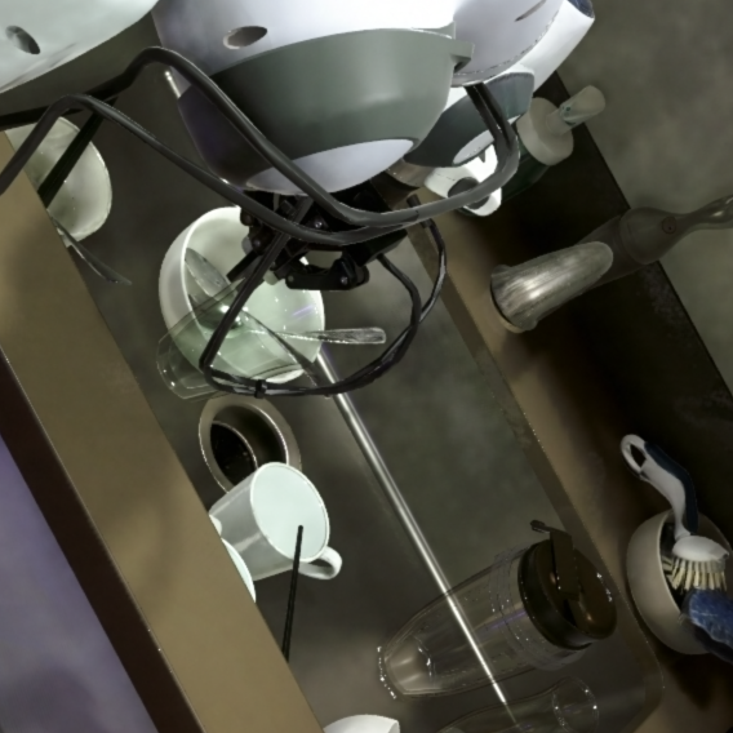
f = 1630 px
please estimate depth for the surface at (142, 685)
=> Roughly 1.06 meters.
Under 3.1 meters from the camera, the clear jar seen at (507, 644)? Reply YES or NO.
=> YES.
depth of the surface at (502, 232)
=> Its depth is about 1.51 meters.
